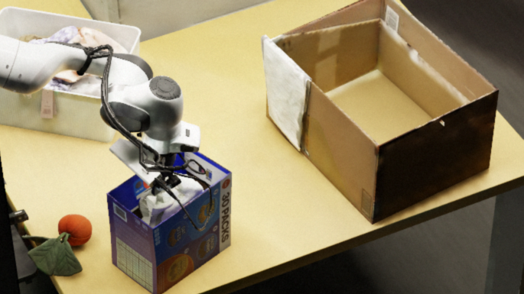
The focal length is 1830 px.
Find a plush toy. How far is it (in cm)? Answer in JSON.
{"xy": [77, 230], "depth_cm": 433.2}
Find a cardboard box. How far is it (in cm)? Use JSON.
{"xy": [373, 117], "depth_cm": 468.6}
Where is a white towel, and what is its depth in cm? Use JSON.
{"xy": [284, 97], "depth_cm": 452.4}
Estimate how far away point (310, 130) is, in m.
4.495
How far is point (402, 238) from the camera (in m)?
5.412
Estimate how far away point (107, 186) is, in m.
4.529
